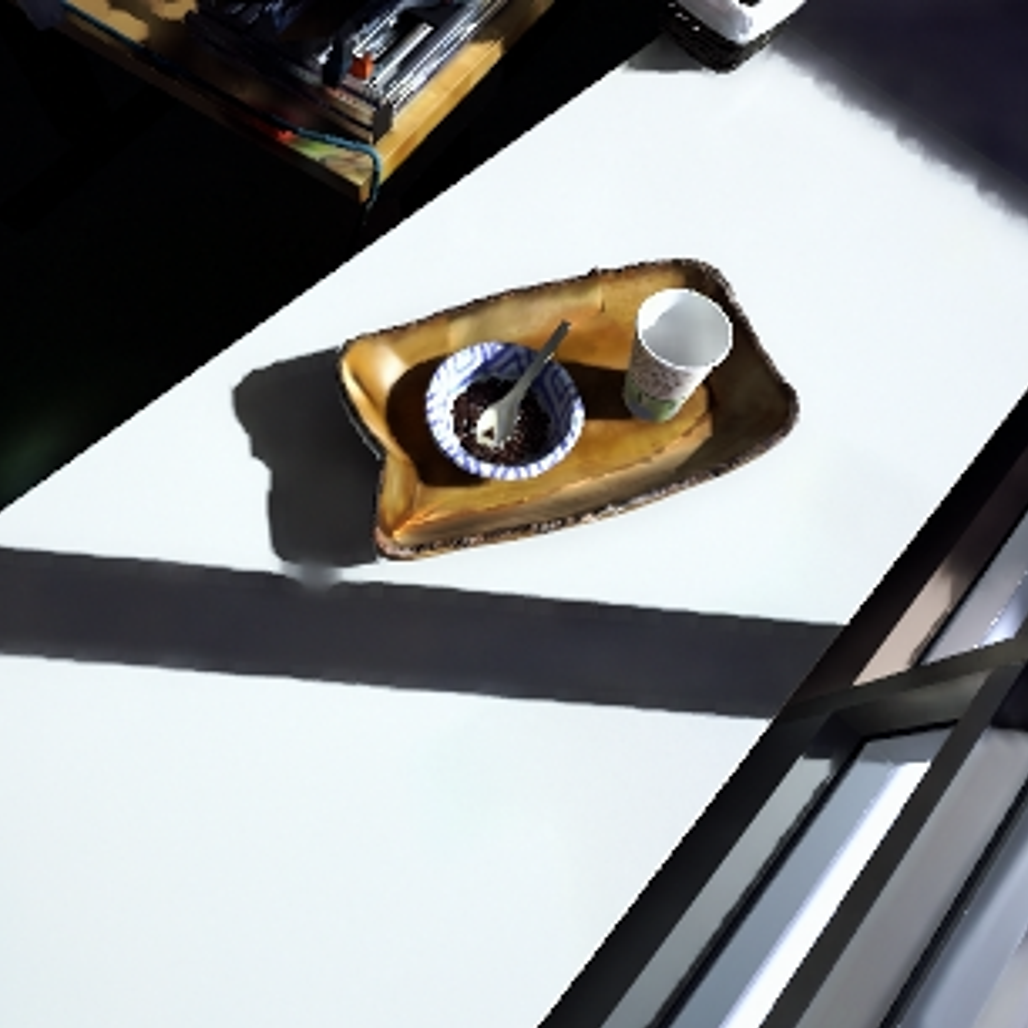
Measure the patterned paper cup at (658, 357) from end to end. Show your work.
Real span ≈ 11.7 cm
Endpoints: (625, 394), (712, 299)
Span in pixels = √((712 - 625)² + (394 - 299)²) = 129 px
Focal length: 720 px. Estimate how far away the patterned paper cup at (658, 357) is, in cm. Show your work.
Distance = focal length × real span / span in pixels = 720 × 11.7 / 129 = 65.3 cm
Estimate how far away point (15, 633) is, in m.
0.63
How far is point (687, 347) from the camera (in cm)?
70.8
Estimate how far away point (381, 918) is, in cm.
57.3
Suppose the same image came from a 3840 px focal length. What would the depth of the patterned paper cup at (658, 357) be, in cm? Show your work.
Distance = focal length × real span / span in pixels = 3840 × 11.7 / 129 = 348.3 cm
